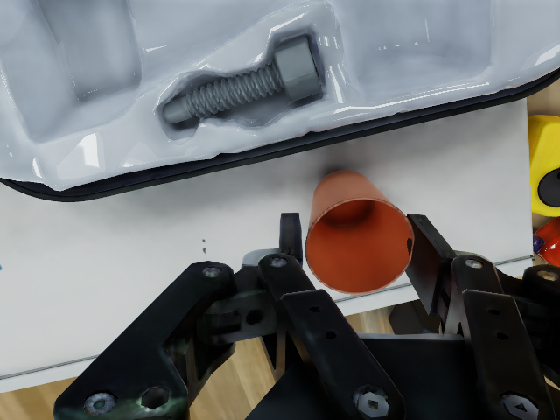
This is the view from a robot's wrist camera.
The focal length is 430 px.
fingertips to the point at column 490, row 228 under 200 millimetres?
Yes
Current distance from fingertips to the point at column 78, row 304?
156 millimetres
sideways move needed to align with the point at column 399, row 164?
28 millimetres right
What distance separates the point at column 399, row 164 from the camera?
202 millimetres
camera image wise should i go up or down to be aiming at the point at column 399, row 164
Up
